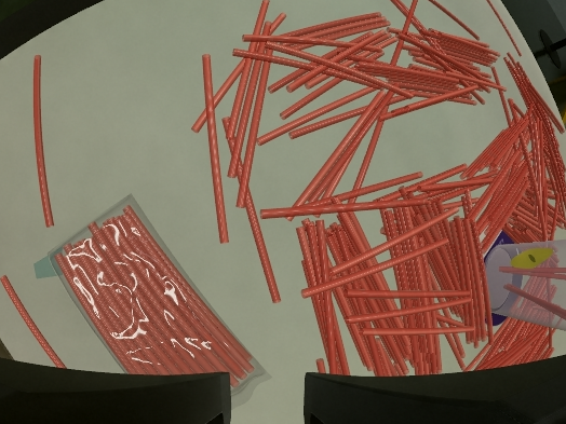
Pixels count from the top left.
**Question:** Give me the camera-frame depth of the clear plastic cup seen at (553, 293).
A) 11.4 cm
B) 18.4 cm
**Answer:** B)

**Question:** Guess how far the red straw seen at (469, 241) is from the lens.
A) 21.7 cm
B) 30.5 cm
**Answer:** A)

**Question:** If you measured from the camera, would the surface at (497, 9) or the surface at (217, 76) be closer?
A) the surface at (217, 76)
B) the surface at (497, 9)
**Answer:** A)

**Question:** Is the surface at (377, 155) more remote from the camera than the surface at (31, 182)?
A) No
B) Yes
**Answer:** B)

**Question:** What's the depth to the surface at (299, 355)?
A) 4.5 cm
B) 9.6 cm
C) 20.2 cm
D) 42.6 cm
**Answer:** C)

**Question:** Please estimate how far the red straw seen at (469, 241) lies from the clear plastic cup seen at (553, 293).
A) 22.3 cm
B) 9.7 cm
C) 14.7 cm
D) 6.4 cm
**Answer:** B)

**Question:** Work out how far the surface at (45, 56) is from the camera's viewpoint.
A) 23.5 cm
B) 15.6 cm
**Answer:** B)

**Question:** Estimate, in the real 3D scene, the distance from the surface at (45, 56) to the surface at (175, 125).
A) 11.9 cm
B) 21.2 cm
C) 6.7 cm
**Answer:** A)

